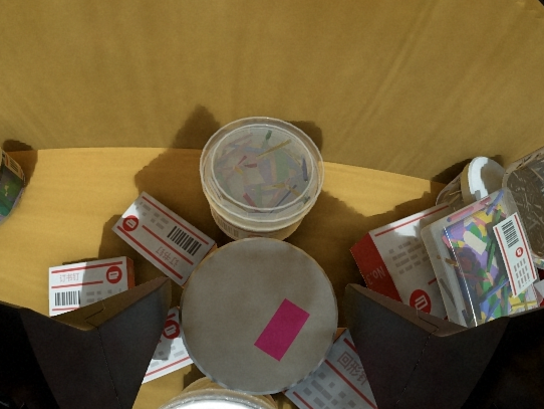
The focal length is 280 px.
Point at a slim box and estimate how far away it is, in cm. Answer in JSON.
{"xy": [165, 239], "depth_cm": 13.7}
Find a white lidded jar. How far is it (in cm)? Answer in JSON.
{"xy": [259, 293], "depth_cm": 9.7}
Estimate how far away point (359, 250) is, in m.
0.13
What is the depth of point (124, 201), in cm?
15.7
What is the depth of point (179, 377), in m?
0.12
